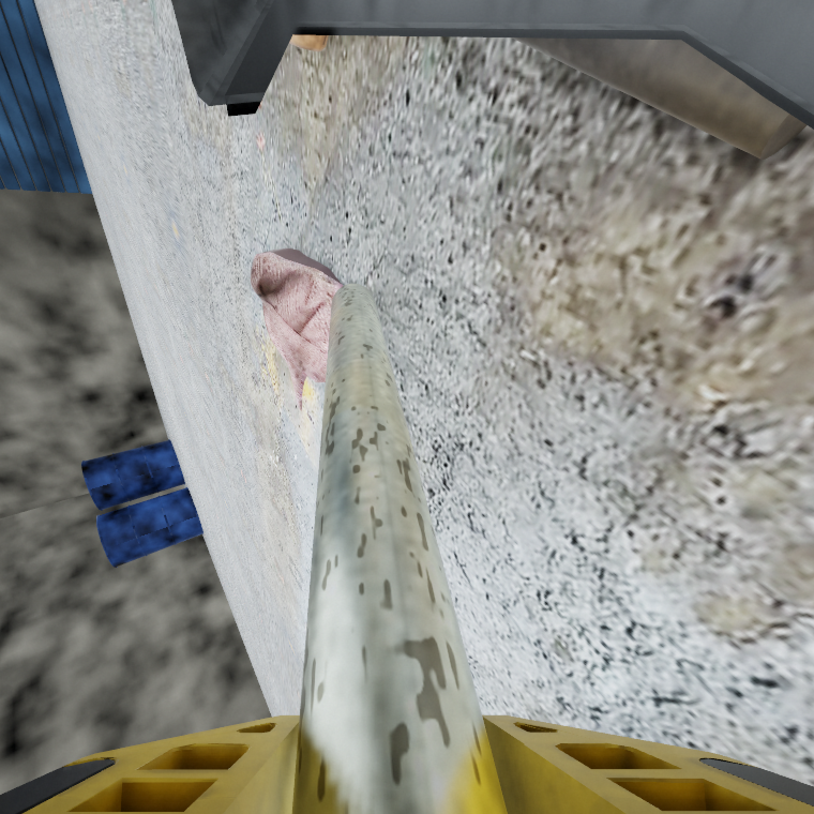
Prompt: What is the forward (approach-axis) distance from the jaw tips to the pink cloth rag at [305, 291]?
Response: About 0.245 metres

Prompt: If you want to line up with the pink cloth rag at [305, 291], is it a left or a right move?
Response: Left

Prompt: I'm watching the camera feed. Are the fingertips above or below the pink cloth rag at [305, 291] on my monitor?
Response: Below

